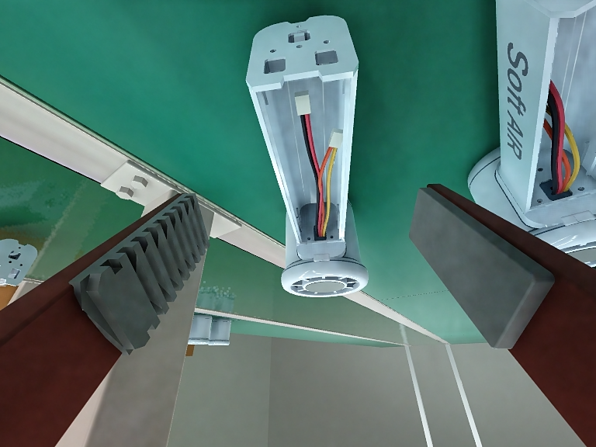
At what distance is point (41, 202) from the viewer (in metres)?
0.171

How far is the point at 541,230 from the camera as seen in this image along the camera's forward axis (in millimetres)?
104

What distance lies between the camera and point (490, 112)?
114 mm

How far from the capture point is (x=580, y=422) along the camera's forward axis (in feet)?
0.104

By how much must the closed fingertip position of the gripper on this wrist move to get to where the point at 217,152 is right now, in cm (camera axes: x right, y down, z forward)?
(-4.9, -3.9, 5.6)

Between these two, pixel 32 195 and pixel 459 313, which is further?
pixel 459 313

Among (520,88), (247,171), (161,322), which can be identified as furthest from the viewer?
(247,171)

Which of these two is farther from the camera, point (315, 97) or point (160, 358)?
point (160, 358)

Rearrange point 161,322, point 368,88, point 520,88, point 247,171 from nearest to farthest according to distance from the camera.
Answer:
point 520,88, point 368,88, point 161,322, point 247,171

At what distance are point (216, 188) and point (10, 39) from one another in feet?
0.328

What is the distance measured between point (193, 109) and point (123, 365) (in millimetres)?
123

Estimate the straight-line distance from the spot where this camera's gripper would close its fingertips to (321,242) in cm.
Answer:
5.8

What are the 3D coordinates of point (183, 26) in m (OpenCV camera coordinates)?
(-0.041, -0.071, 0.082)

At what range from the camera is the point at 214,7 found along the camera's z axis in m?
0.078

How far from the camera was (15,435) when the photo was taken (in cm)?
3.0

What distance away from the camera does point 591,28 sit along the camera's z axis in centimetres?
6.9

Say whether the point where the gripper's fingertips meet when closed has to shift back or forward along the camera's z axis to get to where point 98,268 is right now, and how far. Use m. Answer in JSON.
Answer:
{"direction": "back", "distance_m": 0.036}

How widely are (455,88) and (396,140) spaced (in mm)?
32

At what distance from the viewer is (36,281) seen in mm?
320

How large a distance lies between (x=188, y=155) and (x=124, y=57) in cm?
5.1

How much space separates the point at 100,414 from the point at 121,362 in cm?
1.8

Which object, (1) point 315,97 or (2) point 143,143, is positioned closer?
(1) point 315,97

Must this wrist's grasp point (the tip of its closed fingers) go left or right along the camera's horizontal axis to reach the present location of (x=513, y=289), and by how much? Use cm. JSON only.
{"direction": "right", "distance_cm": 3.3}

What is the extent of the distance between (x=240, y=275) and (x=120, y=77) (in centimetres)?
26.4

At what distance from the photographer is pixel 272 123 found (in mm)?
78

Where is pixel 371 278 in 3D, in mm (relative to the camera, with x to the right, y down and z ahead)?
(111, 83, 344)

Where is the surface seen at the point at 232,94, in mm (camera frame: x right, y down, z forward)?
(-30, -59, 103)
